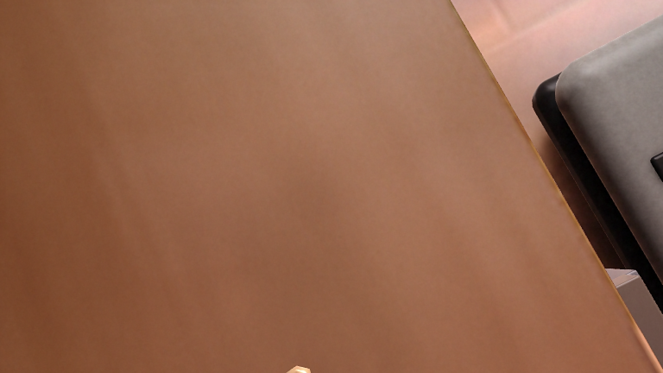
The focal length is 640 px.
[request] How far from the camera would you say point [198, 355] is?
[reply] 211 mm
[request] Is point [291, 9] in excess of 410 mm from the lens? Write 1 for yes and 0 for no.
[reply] 0
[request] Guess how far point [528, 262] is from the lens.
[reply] 198 mm
